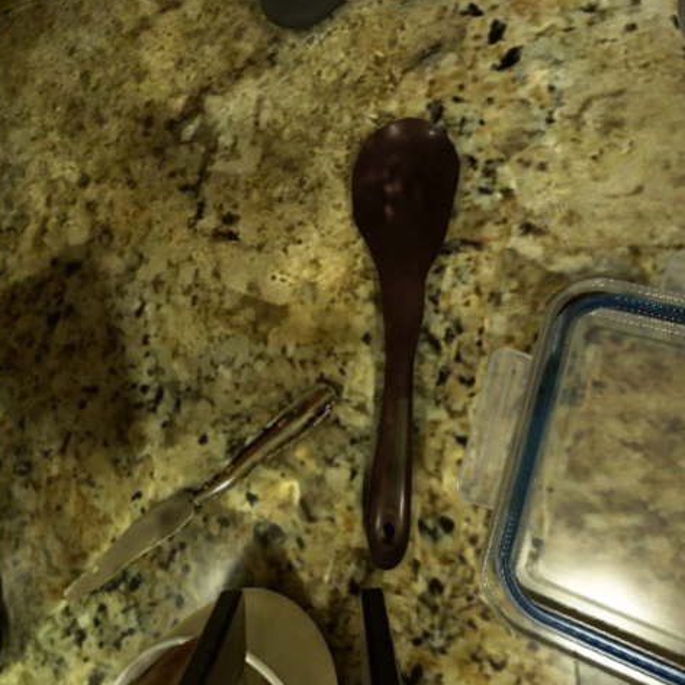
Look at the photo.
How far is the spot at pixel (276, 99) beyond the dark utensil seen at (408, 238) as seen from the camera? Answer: 4.3 cm.
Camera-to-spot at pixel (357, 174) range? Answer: 21.1 cm.
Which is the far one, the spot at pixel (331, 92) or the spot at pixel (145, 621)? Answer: The spot at pixel (331, 92).
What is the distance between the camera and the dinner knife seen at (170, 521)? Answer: 21.0 cm.
